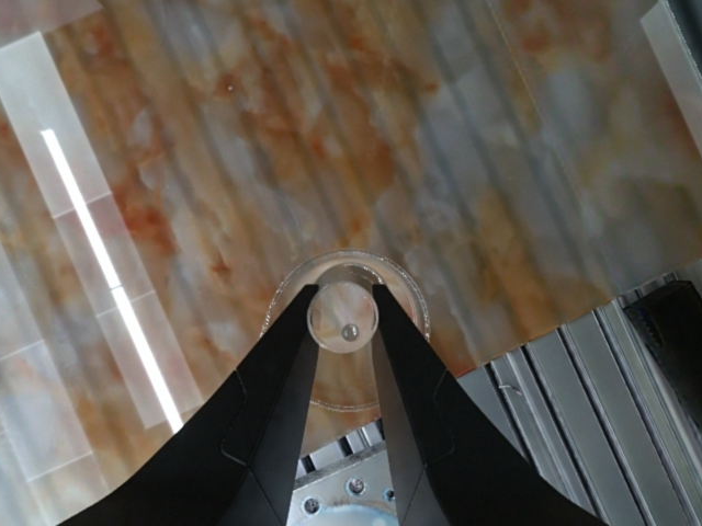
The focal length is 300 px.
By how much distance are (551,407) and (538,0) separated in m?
0.405

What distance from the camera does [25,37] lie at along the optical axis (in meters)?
0.297

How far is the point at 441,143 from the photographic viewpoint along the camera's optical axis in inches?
11.55

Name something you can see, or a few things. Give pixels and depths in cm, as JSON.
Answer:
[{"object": "test tube", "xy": [350, 330], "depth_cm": 23.7}]

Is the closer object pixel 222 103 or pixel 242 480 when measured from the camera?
pixel 242 480

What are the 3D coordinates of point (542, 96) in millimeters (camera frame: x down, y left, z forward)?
(-163, -188, 293)

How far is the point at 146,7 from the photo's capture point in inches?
11.66

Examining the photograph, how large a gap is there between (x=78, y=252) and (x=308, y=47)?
0.989 ft

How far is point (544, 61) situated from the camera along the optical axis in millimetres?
293

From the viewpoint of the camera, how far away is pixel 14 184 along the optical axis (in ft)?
0.972

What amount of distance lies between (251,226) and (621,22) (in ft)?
1.358

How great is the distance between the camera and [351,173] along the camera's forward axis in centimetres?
29.4

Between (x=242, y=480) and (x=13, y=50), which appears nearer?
(x=242, y=480)

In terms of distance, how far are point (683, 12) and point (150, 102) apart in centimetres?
53.5

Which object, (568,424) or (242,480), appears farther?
(568,424)

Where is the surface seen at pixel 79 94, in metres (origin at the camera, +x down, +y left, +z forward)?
(-0.165, 0.266, 0.296)

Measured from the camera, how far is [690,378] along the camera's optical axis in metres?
0.270

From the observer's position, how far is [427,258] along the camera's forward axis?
0.961 feet
